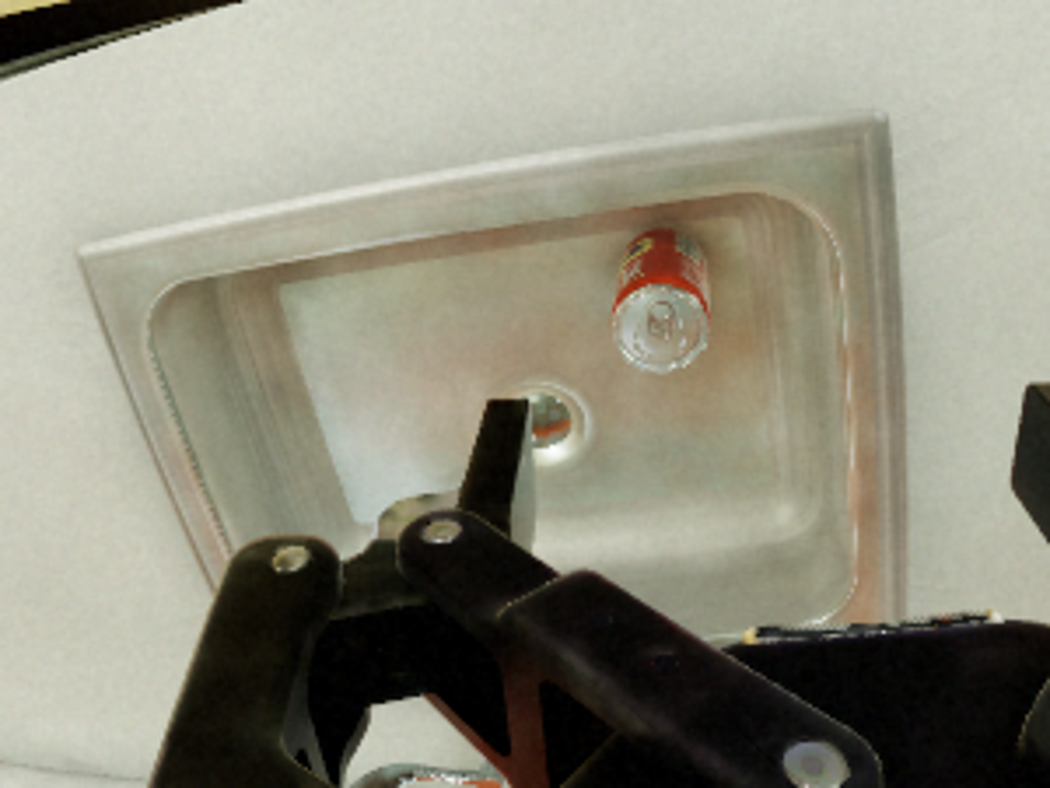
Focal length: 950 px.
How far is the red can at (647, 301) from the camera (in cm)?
52.9
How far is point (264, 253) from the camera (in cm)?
51.6
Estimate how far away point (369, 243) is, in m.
0.51
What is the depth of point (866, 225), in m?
0.48
